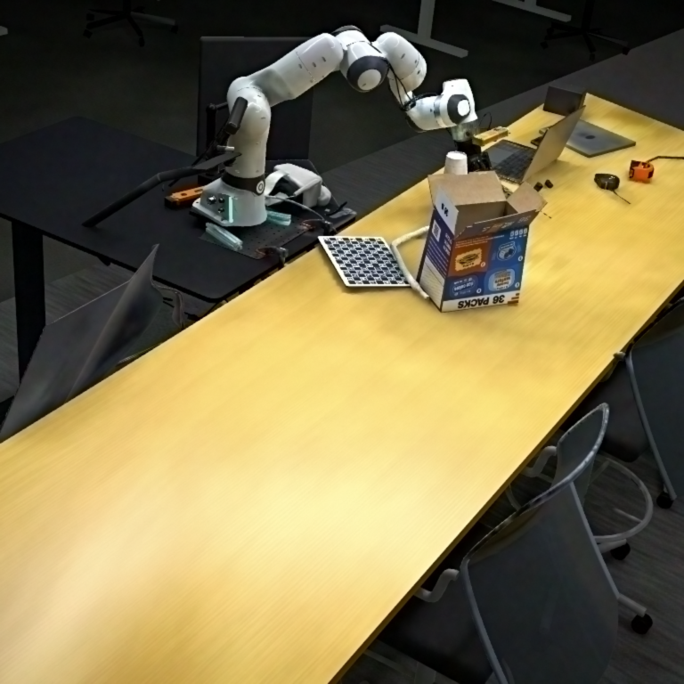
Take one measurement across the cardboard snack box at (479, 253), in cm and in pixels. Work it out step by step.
Actual span ≈ 38.7 cm
Edge pixels: (474, 308), (489, 171)
Span in pixels = √((489 − 474)² + (308 − 171)²) = 138 px
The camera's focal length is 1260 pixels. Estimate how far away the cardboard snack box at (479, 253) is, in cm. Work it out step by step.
Distance from the camera = focal length × actual span ÷ span in pixels = 1260 × 38.7 ÷ 138 = 353.3 cm
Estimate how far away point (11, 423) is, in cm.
270.9
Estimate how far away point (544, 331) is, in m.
3.288
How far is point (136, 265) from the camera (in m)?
3.415
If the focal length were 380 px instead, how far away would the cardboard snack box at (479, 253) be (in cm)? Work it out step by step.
Distance from the camera = focal length × actual span ÷ span in pixels = 380 × 38.7 ÷ 138 = 106.6 cm
